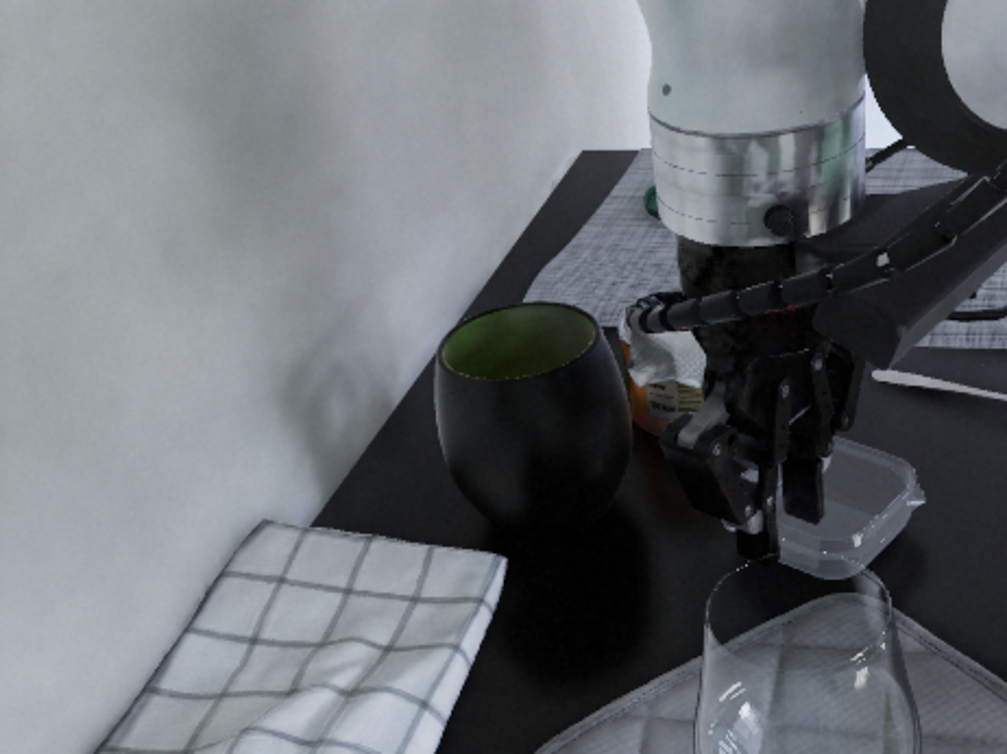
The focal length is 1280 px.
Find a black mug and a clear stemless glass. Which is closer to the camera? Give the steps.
Black mug: pixel (504, 399), depth ≈ 64.5 cm
Clear stemless glass: pixel (824, 661), depth ≈ 54.6 cm
Comparison: 54.6 < 64.5
Closer to the camera: clear stemless glass
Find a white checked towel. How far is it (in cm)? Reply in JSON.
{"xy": [245, 720], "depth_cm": 58.6}
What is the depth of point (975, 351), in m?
0.835
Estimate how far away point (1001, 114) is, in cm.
39.1
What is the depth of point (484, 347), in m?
0.719
